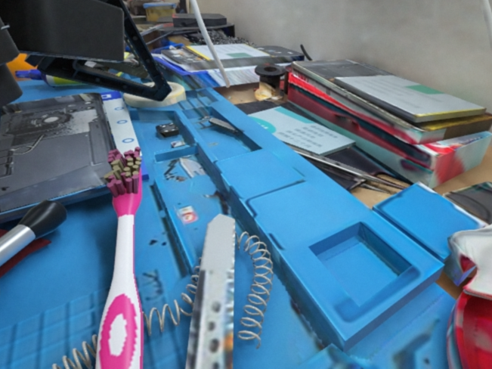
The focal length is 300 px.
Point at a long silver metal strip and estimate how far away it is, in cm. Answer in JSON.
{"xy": [210, 353], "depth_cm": 9.4}
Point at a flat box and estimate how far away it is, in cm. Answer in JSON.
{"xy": [462, 157], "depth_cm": 19.3}
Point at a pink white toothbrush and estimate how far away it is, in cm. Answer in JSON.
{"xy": [128, 326], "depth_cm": 9.4}
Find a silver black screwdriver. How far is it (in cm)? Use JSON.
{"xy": [41, 221], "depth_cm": 13.4}
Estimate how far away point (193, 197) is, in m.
0.174
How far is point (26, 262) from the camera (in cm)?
13.3
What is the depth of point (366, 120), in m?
0.216
